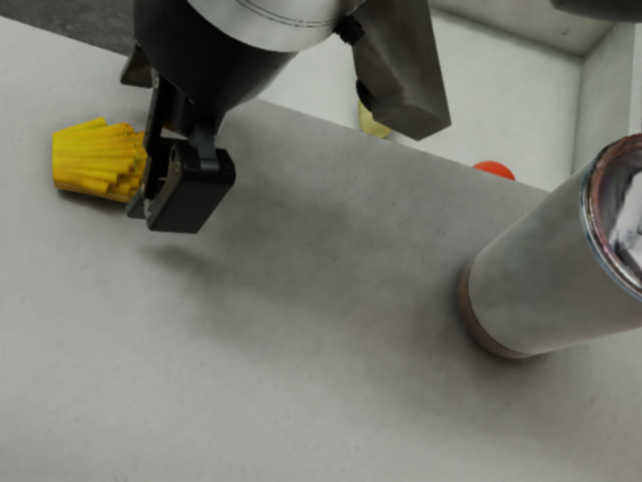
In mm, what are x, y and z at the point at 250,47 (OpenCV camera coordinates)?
(-29, -80, 297)

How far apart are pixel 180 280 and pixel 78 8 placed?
1.206 m

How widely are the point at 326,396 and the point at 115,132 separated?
8.16 inches

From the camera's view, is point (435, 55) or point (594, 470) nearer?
point (435, 55)

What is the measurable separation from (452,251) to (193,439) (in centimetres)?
21.2

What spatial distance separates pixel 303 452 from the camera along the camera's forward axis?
16.89 inches

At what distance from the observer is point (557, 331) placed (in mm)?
401

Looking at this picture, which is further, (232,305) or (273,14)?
(232,305)

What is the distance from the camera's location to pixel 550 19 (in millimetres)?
747

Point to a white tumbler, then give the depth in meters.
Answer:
[567,285], 0.361 meters

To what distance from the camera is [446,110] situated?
0.340 metres

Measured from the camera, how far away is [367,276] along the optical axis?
0.475 meters

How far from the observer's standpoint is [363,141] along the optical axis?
0.508 m

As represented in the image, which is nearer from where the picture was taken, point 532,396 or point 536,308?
point 536,308

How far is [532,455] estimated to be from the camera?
0.462 m

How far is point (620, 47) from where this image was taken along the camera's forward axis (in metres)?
0.713

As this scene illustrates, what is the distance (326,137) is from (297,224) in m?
0.070

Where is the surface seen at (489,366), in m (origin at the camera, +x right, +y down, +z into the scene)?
(0.109, 0.081, 0.475)
